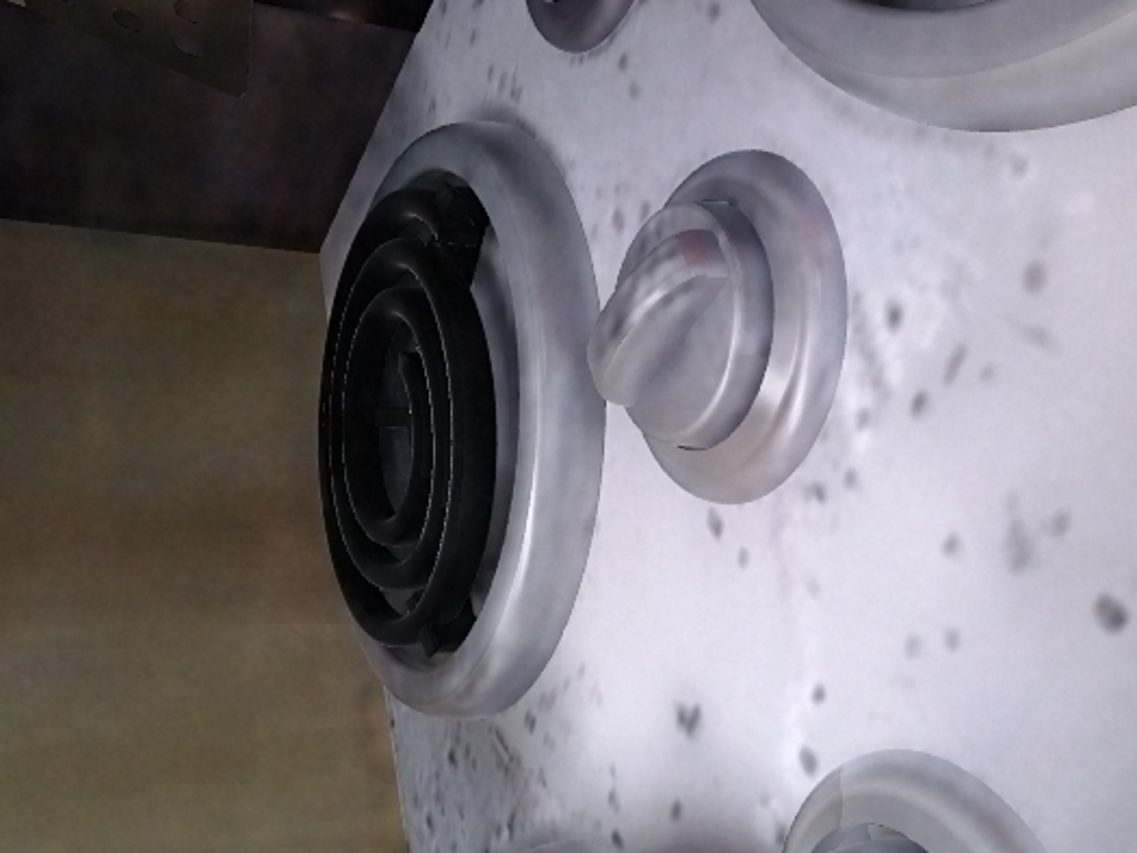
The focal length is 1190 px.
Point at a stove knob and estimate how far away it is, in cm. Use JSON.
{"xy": [700, 340], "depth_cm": 17.2}
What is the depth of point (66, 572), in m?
0.294
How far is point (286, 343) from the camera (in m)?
0.359
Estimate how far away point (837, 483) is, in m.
0.164
